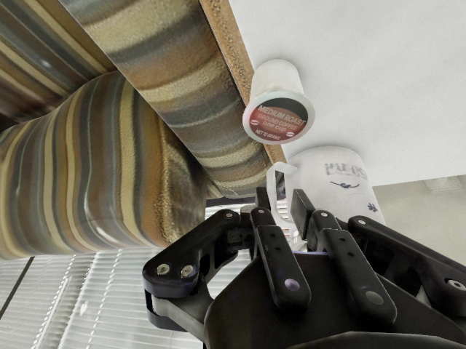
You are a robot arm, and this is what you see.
gripper lateral delta to the white coffee pod at <265, 75>:
Left by 13 mm.
sideways and up-down fingertip shift to the spot at <217, 117>:
Left by 60 mm, then up by 50 mm.
the spot at <220, 186> left/right of gripper:
Left.
